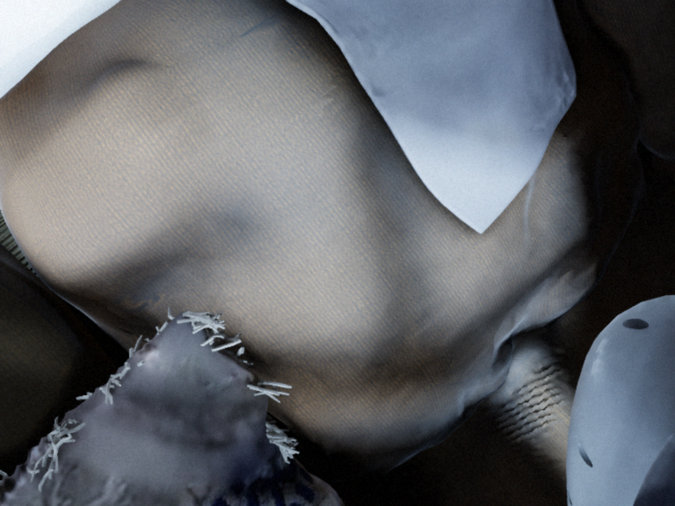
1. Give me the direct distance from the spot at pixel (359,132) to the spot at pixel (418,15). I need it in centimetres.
10.8 centimeters.
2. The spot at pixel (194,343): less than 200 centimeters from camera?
Yep.
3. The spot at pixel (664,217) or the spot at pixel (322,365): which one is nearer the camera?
The spot at pixel (322,365).
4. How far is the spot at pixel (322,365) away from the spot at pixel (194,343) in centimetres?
15.0 centimeters.
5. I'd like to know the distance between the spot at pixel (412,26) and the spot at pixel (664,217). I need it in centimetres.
43.3 centimeters.
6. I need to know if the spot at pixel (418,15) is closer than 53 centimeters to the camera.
Nope.
